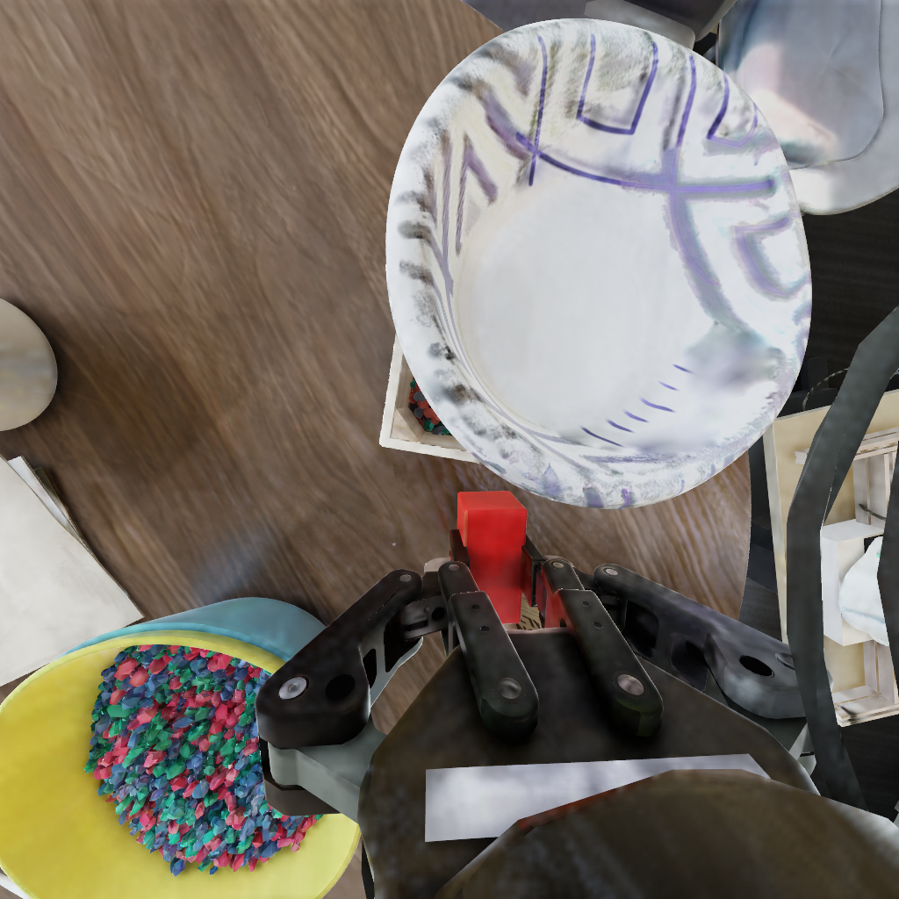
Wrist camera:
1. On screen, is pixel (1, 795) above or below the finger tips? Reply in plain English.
Pixel (1, 795) appears below the finger tips in the camera image.
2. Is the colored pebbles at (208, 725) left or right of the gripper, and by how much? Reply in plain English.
In the left-right direction, the colored pebbles at (208, 725) is displaced from the claw by 16.3 centimeters to the left.
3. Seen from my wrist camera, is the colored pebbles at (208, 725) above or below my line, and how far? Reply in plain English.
According to the wrist camera, the colored pebbles at (208, 725) sits relative to the claw's center line at 11.5 centimeters down.
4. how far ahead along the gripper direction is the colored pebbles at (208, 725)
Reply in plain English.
Looking down the gripper's axis, the fingertips are behind the colored pebbles at (208, 725) by 1.0 centimeters.
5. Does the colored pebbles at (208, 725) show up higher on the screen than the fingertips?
No.
